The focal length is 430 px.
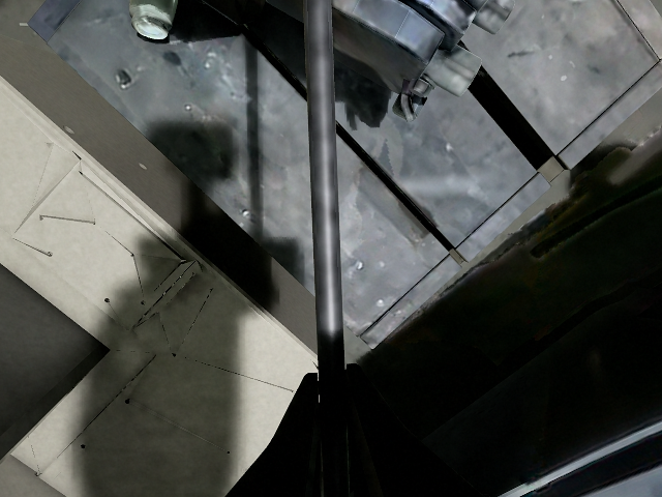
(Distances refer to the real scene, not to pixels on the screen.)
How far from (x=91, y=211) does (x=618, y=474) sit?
0.438 m

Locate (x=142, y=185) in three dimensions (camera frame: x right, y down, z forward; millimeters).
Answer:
(-169, -56, 386)

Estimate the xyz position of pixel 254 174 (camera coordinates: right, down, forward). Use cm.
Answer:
(-4.7, -4.6, 26.8)

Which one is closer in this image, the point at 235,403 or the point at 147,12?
the point at 147,12

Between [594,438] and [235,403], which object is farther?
[235,403]

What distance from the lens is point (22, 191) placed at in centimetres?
35.5

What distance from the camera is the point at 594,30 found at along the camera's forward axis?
25.6cm

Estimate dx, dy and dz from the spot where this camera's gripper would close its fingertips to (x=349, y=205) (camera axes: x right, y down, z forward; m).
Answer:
(0.011, -0.064, 0.163)

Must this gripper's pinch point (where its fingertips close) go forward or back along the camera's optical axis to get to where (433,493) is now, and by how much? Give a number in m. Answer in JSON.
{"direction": "back", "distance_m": 0.055}

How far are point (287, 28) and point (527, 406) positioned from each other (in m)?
0.355

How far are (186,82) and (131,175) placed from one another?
16.4cm

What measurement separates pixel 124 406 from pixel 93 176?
0.211 m

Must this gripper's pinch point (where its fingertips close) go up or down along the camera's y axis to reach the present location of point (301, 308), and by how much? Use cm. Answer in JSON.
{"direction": "down", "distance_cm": 2.9}

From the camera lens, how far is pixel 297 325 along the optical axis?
418mm

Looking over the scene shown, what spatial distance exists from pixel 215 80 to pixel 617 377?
1.186 feet

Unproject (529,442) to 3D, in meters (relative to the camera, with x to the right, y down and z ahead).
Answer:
(0.157, 0.154, 0.340)

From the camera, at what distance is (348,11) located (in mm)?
140

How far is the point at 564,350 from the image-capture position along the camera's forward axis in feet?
1.389

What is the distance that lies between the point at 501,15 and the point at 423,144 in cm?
12.4

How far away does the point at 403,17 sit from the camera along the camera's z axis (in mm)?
139

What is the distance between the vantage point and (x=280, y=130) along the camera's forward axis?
26.3 centimetres

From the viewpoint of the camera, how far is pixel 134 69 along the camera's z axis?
252 millimetres

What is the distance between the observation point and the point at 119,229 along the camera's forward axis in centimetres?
36.3

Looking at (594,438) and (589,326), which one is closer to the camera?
(594,438)

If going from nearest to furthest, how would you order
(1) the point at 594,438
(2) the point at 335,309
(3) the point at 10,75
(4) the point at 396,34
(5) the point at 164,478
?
(2) the point at 335,309, (4) the point at 396,34, (1) the point at 594,438, (3) the point at 10,75, (5) the point at 164,478

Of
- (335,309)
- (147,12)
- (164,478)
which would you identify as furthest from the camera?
(164,478)

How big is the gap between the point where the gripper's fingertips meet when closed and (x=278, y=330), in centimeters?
28.3
